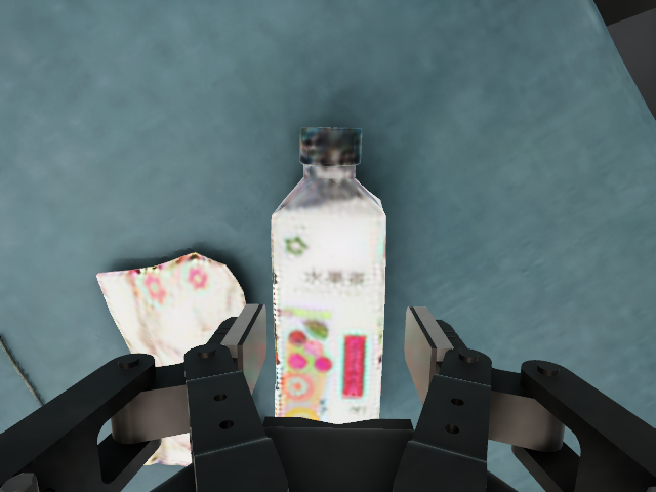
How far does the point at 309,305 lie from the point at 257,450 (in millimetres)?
143

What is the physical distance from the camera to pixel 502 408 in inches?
3.98

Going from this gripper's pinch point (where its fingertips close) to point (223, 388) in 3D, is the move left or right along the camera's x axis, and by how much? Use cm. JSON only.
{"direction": "left", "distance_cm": 2.4}

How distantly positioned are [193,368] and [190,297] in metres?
0.14

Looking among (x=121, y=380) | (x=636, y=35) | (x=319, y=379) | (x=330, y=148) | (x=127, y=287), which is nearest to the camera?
(x=121, y=380)

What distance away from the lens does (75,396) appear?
0.290ft

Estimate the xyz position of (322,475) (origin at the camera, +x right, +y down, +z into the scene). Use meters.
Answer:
(-0.001, 0.039, 0.068)

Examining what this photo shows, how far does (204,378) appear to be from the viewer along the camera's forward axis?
87 mm

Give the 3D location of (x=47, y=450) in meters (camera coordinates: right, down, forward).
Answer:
(-0.051, 0.037, 0.072)

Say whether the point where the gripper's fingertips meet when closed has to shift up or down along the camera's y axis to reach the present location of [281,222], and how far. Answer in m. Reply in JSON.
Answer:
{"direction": "up", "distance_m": 0.044}

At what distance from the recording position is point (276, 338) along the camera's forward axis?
21.1cm

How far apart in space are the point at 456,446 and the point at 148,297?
212 mm

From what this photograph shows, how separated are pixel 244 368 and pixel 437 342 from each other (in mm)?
58

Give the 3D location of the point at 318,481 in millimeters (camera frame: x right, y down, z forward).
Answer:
(-2, 39, 67)

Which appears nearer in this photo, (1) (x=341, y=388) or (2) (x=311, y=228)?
(2) (x=311, y=228)

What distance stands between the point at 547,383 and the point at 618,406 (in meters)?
0.01

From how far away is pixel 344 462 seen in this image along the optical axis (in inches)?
2.80

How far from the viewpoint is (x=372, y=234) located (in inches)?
7.64

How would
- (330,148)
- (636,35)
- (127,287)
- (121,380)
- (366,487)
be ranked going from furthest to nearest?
(636,35) > (127,287) > (330,148) > (121,380) > (366,487)

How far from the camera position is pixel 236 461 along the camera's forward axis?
0.06m

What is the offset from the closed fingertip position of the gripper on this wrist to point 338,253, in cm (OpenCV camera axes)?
(0.2, -2.9, 4.6)

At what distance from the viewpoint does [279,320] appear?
0.21m

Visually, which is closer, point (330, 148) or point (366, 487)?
point (366, 487)

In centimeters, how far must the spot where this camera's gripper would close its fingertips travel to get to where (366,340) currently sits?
6.5

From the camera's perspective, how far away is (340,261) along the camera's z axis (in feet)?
0.65
